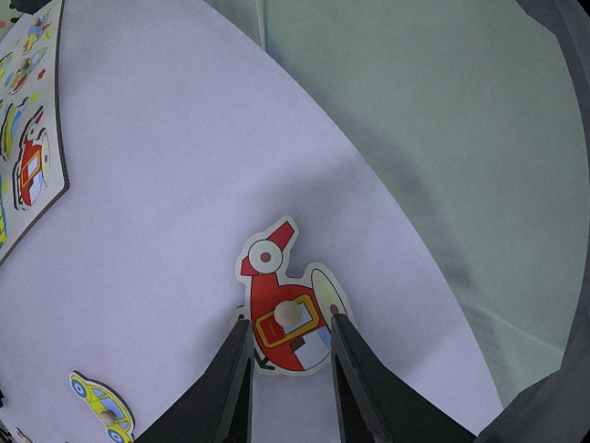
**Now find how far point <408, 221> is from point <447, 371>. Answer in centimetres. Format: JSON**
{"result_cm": 10.4}

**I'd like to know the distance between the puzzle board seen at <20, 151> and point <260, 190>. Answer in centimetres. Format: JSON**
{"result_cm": 21.2}

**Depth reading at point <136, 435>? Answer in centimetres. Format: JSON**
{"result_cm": 11.3}

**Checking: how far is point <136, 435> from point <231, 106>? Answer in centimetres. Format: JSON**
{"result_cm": 23.7}

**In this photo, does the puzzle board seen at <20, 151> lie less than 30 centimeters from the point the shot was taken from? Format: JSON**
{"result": true}

